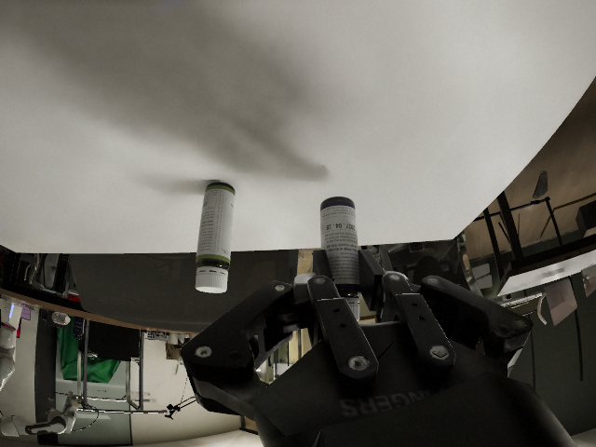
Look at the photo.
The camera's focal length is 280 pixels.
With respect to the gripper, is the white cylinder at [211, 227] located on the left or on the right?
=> left
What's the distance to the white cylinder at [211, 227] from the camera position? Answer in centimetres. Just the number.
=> 18.3
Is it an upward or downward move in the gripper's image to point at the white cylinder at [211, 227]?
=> up
